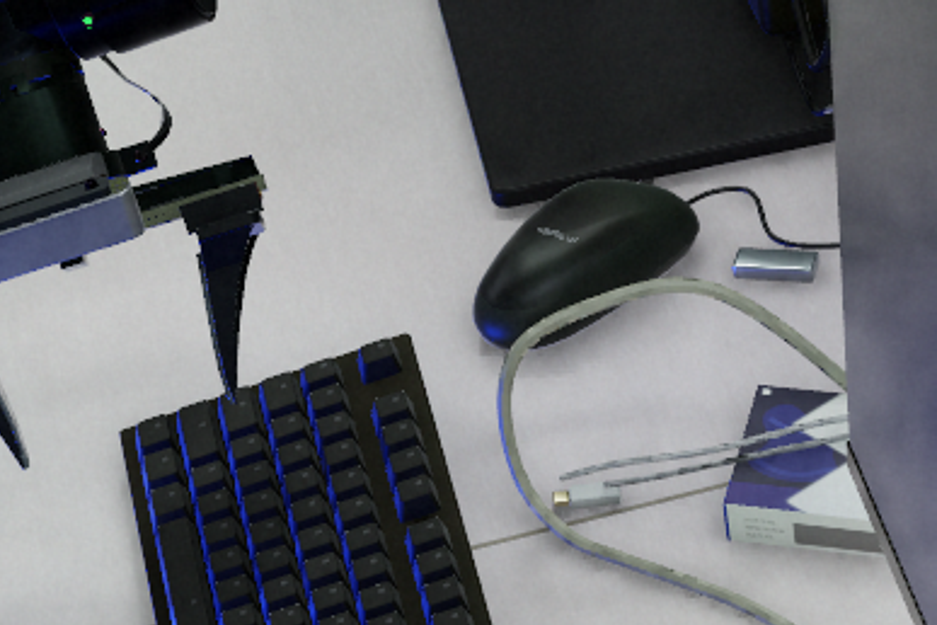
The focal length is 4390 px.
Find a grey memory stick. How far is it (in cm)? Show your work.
Location: (802, 272)
Edges: (733, 262), (817, 267)
Size in the image = √((817 - 733)² + (267 - 262)²) = 84 px
True size ≈ 3.7 cm
Depth = focal length × true size / size in the image = 4390 × 3.7 / 84 = 193.4 cm
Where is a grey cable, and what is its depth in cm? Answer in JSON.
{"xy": [775, 621], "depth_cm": 177.0}
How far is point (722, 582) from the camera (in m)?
1.802
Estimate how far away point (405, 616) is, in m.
1.772
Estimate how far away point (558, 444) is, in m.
1.885
